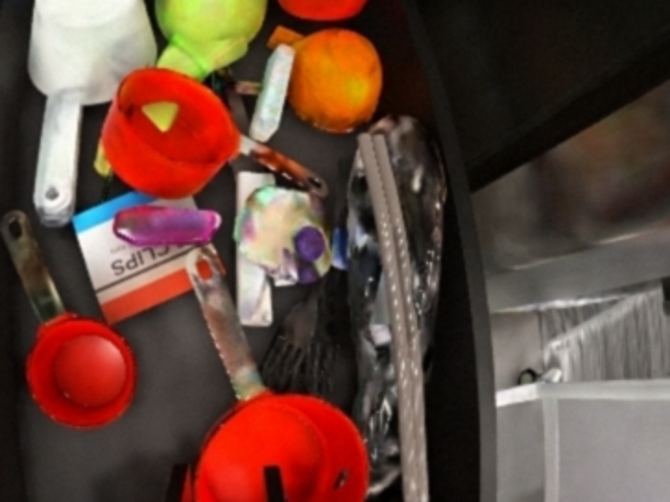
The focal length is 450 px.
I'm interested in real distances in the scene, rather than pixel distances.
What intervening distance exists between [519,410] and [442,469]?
3.693 feet

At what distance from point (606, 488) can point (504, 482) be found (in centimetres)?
45.1

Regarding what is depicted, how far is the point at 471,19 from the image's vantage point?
0.297m

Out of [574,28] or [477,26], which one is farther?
[477,26]

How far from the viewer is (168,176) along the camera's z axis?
0.219 m

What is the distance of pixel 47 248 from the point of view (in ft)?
0.751

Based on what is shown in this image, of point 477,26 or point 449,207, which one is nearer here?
point 449,207

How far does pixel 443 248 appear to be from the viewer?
0.870 feet

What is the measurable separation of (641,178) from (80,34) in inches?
11.73

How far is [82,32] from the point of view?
0.652 feet

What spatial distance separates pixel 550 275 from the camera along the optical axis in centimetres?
31.5

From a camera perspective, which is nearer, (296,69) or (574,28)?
(574,28)

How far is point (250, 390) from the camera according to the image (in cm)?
21.0

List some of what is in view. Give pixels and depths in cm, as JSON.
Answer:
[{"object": "red cup", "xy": [294, 421], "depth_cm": 26.0}, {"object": "white cup", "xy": [106, 41], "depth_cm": 21.2}]

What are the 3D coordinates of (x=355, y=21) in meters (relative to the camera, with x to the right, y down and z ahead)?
(0.024, -0.188, 0.344)

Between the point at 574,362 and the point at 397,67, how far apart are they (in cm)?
139.2

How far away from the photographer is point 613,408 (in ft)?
2.516

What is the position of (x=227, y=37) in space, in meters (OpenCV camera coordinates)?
(-0.066, -0.143, 0.274)
